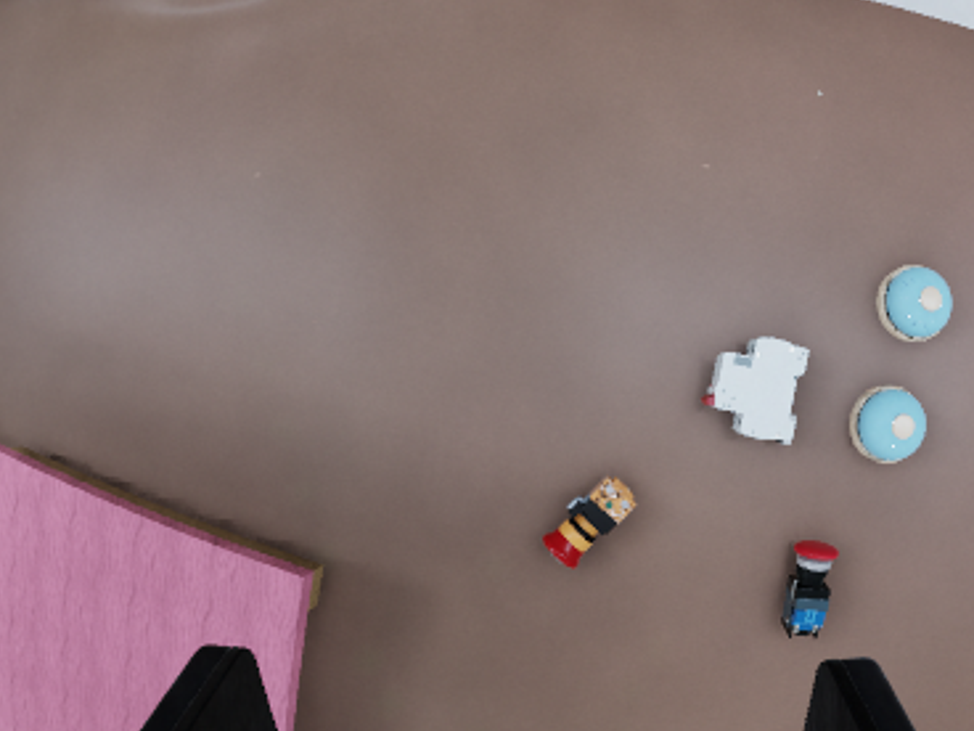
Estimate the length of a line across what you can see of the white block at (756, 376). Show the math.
Real span ~ 7.5 cm
Endpoints: (744, 433), (764, 339)
Span in the image = sqrt((764 - 744)**2 + (433 - 339)**2) = 96 px
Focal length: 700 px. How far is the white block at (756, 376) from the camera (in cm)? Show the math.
Distance from the camera = focal length * real span / span in the image = 700 * 7.5 / 96 = 54.7 cm
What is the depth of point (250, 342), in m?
0.591
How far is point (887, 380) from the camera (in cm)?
56.3
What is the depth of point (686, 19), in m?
0.574
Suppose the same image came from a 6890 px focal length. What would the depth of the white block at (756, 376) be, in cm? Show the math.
Distance from the camera = focal length * real span / span in the image = 6890 * 7.5 / 96 = 538.3 cm
